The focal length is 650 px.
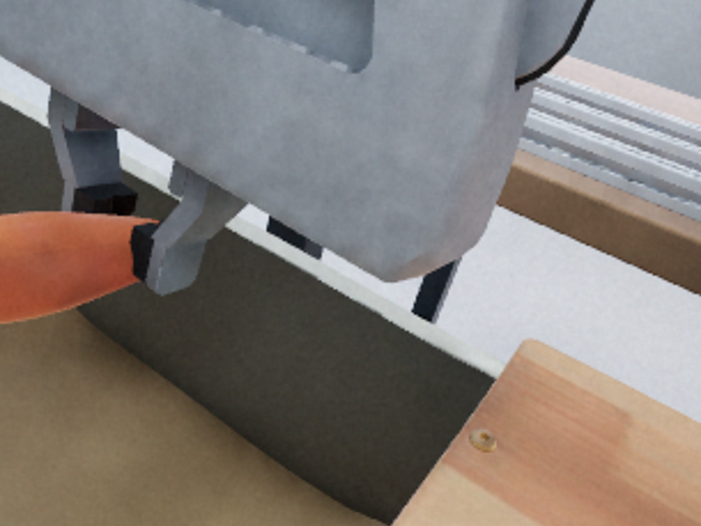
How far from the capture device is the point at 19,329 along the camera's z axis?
0.29 meters

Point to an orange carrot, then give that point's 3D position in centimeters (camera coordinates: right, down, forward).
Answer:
(5, 285), at (-8.7, 0.6, 15.7)

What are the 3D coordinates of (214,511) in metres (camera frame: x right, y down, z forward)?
(-0.053, 0.095, 0.246)

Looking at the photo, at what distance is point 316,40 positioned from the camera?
13.9 centimetres

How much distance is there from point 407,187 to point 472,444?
0.223 feet

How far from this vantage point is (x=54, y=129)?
197 mm

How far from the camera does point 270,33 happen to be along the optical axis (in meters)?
0.14

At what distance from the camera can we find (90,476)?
0.794ft

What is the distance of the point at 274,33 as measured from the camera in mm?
144

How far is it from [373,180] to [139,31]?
0.247ft

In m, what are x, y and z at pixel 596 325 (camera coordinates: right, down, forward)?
(0.508, 0.130, 1.379)

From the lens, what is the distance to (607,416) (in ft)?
0.60

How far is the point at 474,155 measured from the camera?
5.02 inches
